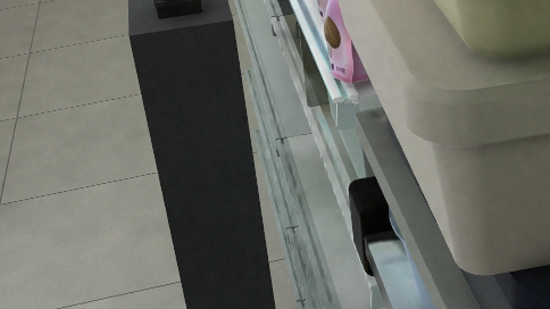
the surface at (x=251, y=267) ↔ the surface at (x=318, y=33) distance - 0.45 m
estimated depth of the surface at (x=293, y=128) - 2.09 m
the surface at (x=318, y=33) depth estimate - 1.16 m
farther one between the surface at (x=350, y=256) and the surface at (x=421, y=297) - the surface at (x=350, y=256)
